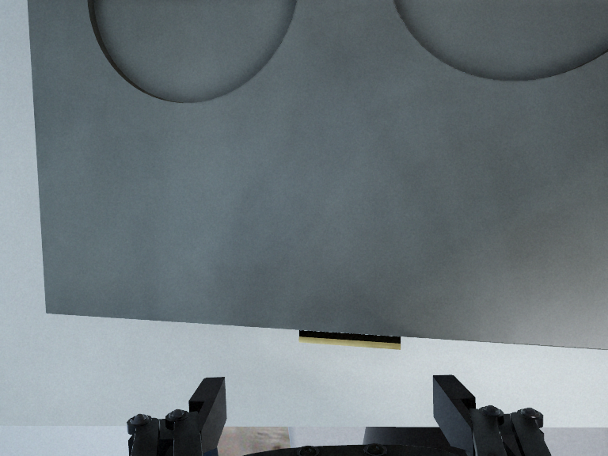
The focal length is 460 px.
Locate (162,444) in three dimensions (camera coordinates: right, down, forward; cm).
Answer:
(-3.8, 5.9, 12.5)

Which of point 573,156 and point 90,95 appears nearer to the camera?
point 573,156

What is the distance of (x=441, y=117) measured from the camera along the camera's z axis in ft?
0.472

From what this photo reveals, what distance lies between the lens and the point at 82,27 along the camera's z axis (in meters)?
0.169

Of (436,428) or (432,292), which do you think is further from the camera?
(436,428)

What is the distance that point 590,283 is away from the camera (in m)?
0.139

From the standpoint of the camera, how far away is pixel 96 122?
17.1cm

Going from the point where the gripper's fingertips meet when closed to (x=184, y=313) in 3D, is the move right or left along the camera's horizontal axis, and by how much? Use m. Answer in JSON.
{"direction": "left", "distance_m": 0.053}

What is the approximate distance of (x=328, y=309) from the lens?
0.158m

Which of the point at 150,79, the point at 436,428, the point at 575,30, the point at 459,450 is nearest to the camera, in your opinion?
the point at 575,30

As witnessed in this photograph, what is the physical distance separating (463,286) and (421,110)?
0.188 feet

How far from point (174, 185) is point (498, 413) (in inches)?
4.99

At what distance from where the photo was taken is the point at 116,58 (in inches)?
6.69

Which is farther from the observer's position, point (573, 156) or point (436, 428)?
point (436, 428)

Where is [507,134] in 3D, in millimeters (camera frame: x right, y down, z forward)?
(62, -28, 140)

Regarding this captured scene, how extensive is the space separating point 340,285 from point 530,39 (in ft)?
0.315

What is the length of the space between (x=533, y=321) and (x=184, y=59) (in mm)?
146

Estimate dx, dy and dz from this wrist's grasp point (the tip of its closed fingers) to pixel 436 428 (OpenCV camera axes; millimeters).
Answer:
(79, 74, 146)

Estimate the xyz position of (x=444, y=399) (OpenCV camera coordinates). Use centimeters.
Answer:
(4.4, 5.4, 14.6)

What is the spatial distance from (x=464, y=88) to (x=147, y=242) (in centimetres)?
12.1

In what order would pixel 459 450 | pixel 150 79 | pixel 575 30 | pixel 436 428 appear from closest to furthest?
pixel 575 30 → pixel 150 79 → pixel 459 450 → pixel 436 428

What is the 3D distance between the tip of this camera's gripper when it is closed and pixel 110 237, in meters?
0.100

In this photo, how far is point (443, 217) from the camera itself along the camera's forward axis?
14.6 centimetres

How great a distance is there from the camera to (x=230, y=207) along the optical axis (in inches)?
6.39

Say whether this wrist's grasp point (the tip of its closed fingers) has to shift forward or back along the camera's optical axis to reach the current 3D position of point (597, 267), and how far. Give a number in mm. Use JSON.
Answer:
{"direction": "back", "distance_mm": 21}

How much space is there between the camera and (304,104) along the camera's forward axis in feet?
0.502

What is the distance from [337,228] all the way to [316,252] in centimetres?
1.1
